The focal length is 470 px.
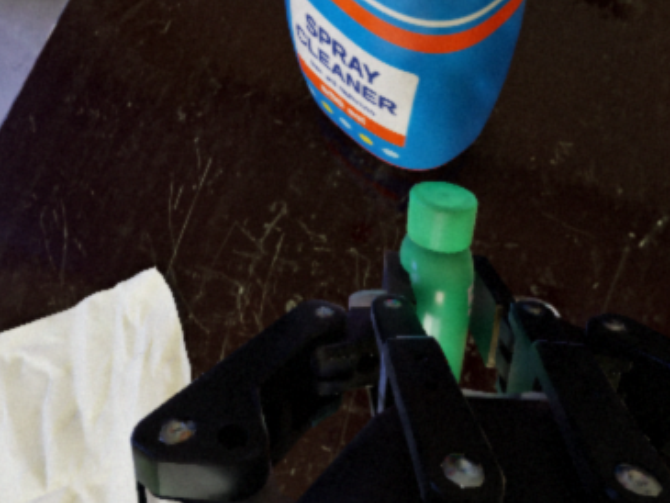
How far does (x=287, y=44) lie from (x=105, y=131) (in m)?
0.131

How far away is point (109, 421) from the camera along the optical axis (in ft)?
0.882

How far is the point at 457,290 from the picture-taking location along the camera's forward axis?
147 millimetres

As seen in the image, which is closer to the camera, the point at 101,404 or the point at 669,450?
the point at 669,450

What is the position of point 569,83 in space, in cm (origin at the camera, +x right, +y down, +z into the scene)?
(14.3, -10.3, 27.5)

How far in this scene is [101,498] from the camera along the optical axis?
0.262m

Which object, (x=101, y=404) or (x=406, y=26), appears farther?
(x=101, y=404)

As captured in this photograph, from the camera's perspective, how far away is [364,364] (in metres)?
0.127

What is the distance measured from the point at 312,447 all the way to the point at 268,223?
125 millimetres

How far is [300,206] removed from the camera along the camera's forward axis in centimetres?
27.9

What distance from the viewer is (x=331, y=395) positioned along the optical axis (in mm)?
126

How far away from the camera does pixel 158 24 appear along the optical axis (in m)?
0.309

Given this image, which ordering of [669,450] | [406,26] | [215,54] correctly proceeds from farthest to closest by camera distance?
1. [215,54]
2. [406,26]
3. [669,450]

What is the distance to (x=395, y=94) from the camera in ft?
0.610

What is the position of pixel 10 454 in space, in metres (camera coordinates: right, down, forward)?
(-0.174, 0.107, 0.263)

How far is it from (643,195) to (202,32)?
29.2 centimetres

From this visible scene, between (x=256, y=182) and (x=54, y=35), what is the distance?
185mm

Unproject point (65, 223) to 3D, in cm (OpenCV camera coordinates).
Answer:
(-16.8, -1.9, 29.2)

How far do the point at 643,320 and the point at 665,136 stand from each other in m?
0.108

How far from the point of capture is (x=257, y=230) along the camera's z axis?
0.917 feet

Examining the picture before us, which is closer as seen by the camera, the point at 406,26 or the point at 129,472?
the point at 406,26

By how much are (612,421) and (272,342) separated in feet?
0.221

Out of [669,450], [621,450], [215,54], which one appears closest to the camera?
[621,450]
